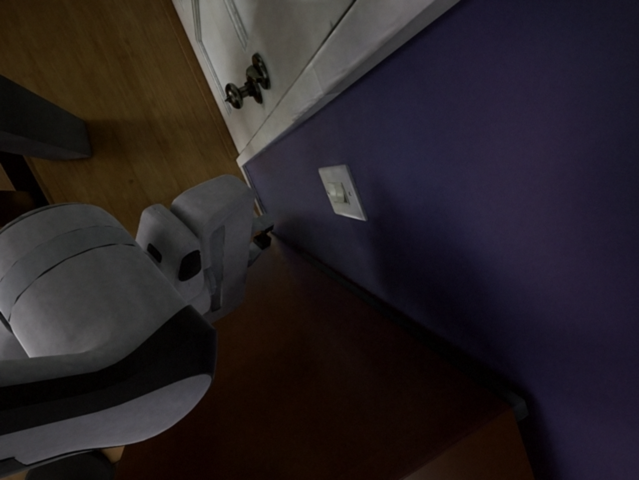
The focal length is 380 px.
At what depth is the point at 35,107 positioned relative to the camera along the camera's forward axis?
1.06 meters

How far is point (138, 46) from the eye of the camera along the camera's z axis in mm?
1506

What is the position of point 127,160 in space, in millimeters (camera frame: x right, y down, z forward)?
(-783, -325, 1545)

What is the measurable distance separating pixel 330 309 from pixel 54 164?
1409 mm

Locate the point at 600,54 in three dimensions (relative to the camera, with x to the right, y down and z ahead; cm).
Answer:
(12.0, -7.9, 16.1)

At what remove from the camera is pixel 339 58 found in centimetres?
33.7

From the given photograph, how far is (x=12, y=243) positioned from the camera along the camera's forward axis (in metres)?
0.24

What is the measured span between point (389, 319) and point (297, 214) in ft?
1.67

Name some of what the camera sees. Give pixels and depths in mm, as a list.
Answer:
- light switch (340, 174): 511 mm

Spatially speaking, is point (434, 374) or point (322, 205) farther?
point (322, 205)

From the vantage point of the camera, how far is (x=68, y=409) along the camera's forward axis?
0.575 ft

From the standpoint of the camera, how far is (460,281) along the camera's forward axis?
35.4 centimetres

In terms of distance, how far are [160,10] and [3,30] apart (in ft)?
1.83

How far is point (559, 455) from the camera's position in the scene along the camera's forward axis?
326mm

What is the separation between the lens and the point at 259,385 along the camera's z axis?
497 mm

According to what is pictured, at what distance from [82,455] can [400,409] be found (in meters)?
1.81

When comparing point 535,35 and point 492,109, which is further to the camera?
point 492,109

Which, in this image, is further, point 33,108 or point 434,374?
point 33,108
